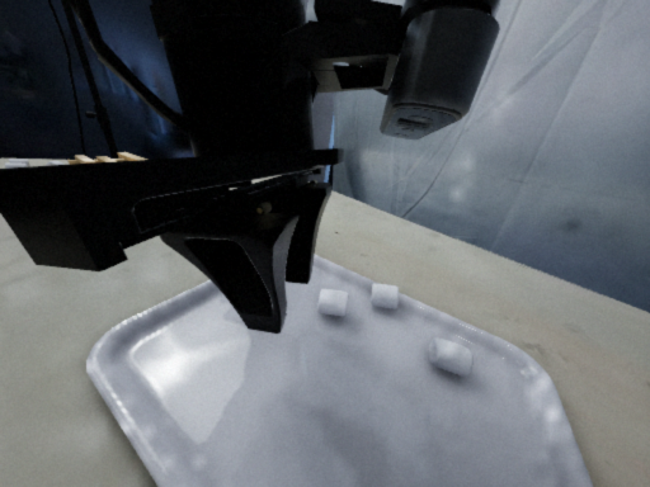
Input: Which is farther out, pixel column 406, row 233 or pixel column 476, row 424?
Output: pixel column 406, row 233
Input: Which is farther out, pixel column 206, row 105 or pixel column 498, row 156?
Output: pixel column 498, row 156
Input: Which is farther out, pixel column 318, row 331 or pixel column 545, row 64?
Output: pixel column 545, row 64
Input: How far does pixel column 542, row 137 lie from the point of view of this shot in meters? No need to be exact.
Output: 0.40 m
